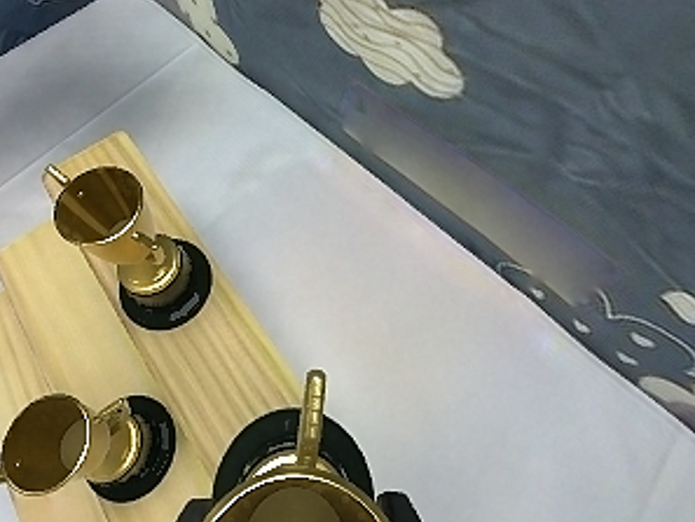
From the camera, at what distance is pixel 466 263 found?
430 mm

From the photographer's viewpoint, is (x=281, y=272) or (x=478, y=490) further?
(x=281, y=272)

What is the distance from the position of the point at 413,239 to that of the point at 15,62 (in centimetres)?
45.7

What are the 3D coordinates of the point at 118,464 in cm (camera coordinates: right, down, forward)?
(-10.5, 8.6, 24.0)

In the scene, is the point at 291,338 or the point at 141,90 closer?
the point at 291,338

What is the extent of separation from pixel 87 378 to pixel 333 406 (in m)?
0.172

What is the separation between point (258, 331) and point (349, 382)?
0.154m

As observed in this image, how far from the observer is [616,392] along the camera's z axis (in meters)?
0.407

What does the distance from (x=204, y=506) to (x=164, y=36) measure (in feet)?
1.720

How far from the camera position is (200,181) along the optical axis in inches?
17.19

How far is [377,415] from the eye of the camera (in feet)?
1.277

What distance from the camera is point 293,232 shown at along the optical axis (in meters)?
0.427

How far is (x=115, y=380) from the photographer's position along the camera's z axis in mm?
286

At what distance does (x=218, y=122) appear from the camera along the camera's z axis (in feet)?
1.501

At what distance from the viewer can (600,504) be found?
38.4 cm

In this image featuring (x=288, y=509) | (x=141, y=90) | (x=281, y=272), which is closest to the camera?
(x=288, y=509)

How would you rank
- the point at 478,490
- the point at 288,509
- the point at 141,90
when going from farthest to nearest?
1. the point at 141,90
2. the point at 478,490
3. the point at 288,509

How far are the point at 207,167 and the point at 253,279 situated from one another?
118mm

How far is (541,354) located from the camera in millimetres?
411

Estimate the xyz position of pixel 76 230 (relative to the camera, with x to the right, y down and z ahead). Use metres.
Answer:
(-0.103, -0.014, 0.179)

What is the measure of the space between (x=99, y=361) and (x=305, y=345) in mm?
155

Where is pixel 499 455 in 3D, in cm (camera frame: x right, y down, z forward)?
(10.0, 12.2, 38.8)
